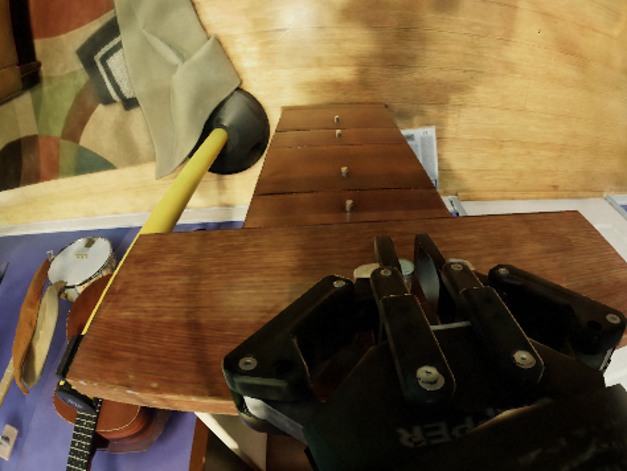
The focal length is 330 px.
Q1. In this picture, how far from the camera is the spot at pixel [163, 368]? A rough figure will do.
A1. 0.14 meters

Q2. I need the actual distance from the spot at pixel [470, 98] to the khaki cloth near [166, 23], not the on-screen one. A rough figure will do.
A2. 1.11 meters

Q3. Depth estimate for the drawer near [327, 114], please. A rough figure will do.
A3. 1.00 meters

Q4. Compare the depth of the spot at pixel [598, 56] and the spot at pixel [584, 271]. Which is farther?
A4. the spot at pixel [598, 56]

Q5. Compare the depth of the khaki cloth near [166, 23] and the spot at pixel [470, 98]. Which is farther?
A5. the spot at pixel [470, 98]

Q6. Say the depth of the spot at pixel [373, 66]. A rough figure will do.
A6. 1.01 meters

Q7. If you stretched a string from the drawer near [327, 114] straight to the spot at pixel [598, 56], how long would it be? A rough figure will do.
A7. 1.21 meters

Q8. Is the spot at pixel [244, 463] nearer than 0.7 meters to the camera or not? Return a boolean.
A8. true

